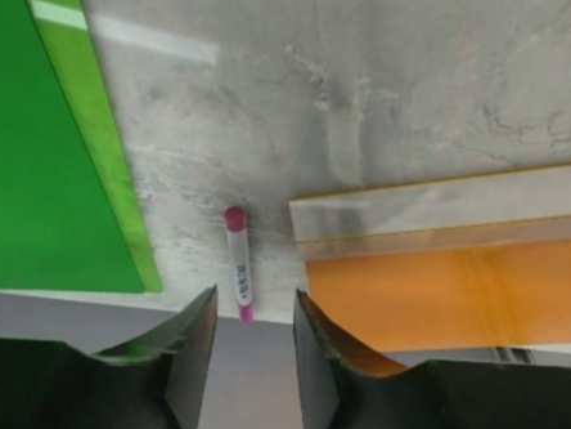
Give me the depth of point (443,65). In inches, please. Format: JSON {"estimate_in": 3.8}
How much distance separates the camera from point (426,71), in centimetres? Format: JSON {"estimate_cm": 9.9}
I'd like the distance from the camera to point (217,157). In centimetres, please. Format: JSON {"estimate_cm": 11.9}
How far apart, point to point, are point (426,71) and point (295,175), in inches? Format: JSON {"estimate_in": 2.2}
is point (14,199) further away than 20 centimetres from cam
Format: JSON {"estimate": false}
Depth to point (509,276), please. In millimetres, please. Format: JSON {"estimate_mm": 178}
